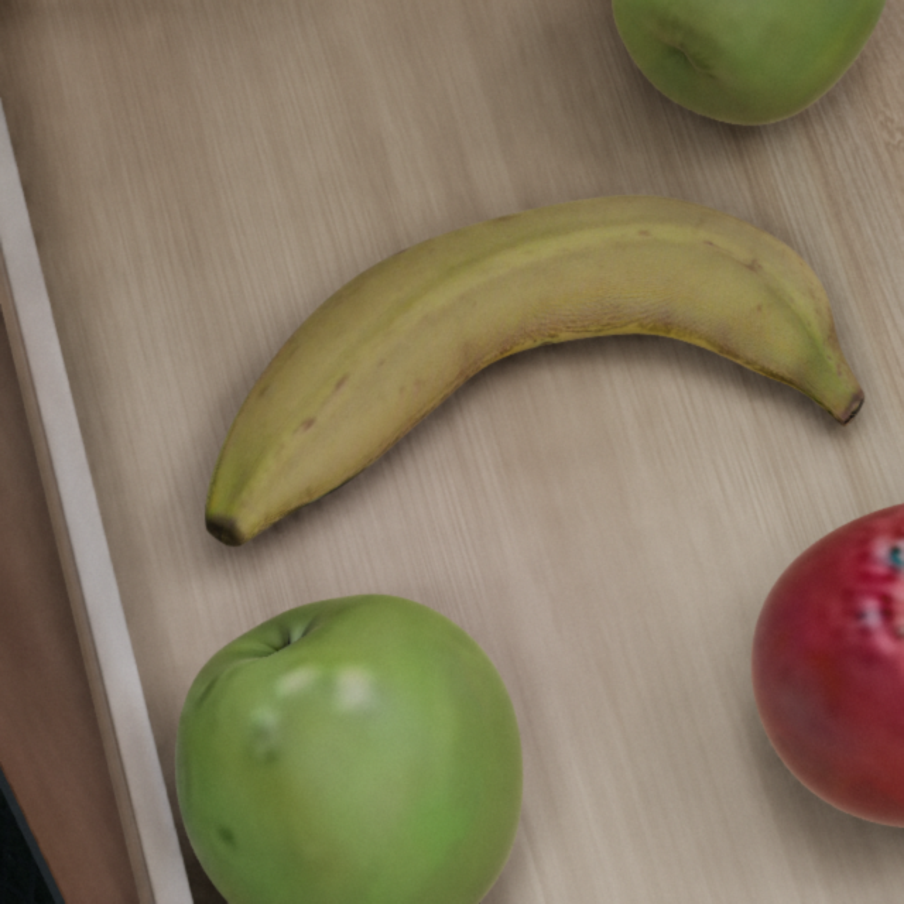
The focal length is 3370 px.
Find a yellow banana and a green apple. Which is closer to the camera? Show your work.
Yellow banana: at (569, 286), depth ≈ 84.6 cm
Green apple: at (394, 776), depth ≈ 73.0 cm
Comparison: 73.0 < 84.6
Closer to the camera: green apple
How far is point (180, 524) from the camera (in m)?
0.84
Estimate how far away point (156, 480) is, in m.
0.84
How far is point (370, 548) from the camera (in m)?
0.84
